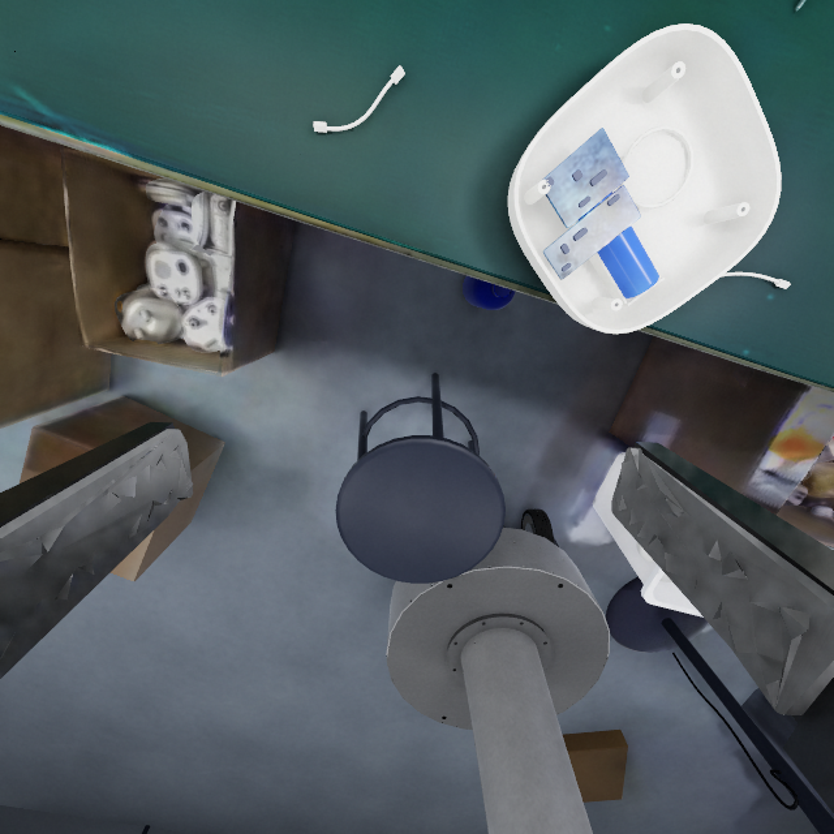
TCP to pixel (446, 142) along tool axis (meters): 0.157
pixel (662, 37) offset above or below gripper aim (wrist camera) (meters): 0.130 up
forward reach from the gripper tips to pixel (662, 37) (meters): 0.135
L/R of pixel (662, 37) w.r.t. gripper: right
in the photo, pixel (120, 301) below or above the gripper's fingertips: above
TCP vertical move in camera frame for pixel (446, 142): up
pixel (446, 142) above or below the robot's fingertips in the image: above
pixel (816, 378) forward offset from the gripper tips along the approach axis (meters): 0.158
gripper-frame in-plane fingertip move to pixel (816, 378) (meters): 0.248 to the right and 0.021 down
